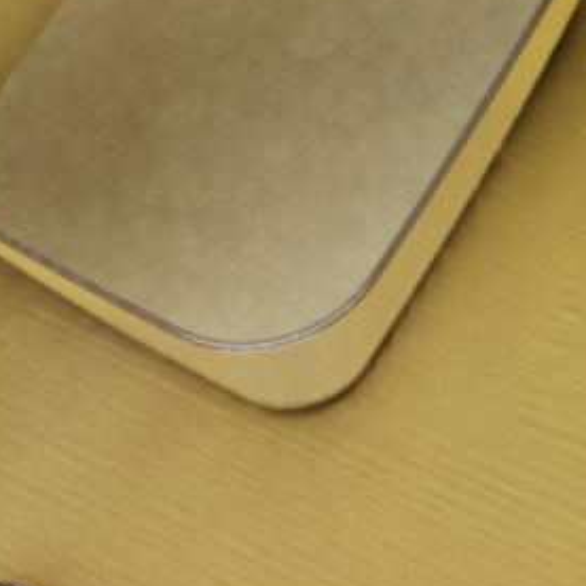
Kindly provide the distance between the surface at [491, 15] and the surface at [271, 70]. 0.072 m
What is the depth value of the surface at [265, 161]? 0.378 m
Give me the depth of the surface at [288, 195]. 0.373 m
